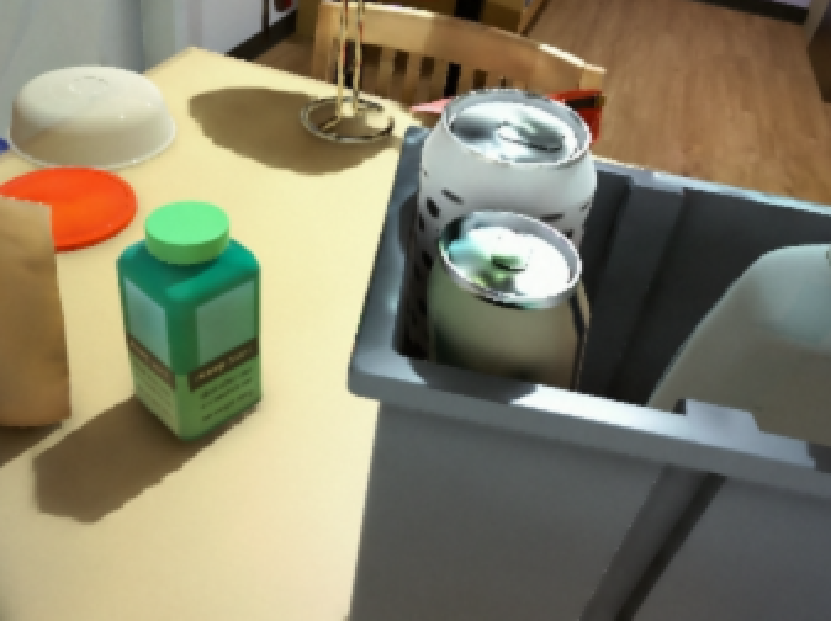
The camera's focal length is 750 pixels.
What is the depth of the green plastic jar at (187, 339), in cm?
57.2
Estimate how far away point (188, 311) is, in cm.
51.9
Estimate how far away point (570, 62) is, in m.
1.127
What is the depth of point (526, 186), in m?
0.256
